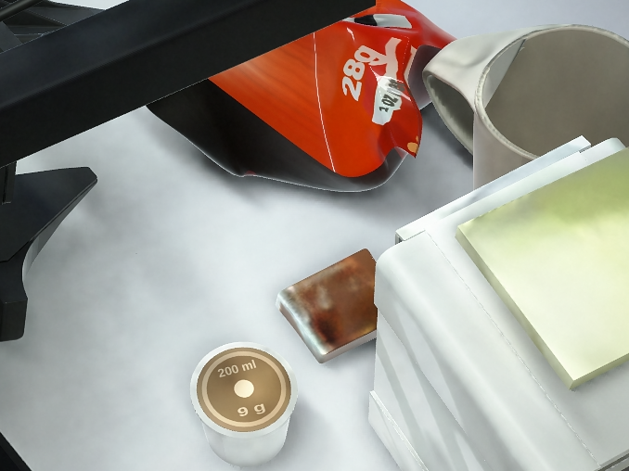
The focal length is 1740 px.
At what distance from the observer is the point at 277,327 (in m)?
0.809

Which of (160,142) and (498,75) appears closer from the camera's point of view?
(498,75)

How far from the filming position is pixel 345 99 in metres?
0.801

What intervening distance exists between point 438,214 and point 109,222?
22.1 centimetres

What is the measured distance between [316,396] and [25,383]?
13.3cm

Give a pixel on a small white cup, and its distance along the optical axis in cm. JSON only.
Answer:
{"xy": [250, 423], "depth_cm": 73.1}

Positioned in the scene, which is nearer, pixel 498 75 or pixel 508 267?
pixel 508 267

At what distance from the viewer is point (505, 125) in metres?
0.818

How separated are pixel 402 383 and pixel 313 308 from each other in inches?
3.71

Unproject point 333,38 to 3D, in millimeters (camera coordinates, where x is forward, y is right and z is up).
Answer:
(804, 9, 91)

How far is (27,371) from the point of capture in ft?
2.612

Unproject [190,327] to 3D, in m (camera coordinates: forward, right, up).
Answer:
(0.809, -0.057, -0.043)

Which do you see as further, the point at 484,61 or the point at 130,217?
the point at 130,217

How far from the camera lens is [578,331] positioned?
63.4 cm

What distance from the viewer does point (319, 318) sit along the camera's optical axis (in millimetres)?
794

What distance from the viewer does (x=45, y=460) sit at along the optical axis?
77.2 centimetres

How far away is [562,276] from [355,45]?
19.7 centimetres

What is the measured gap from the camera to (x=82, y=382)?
0.793 metres
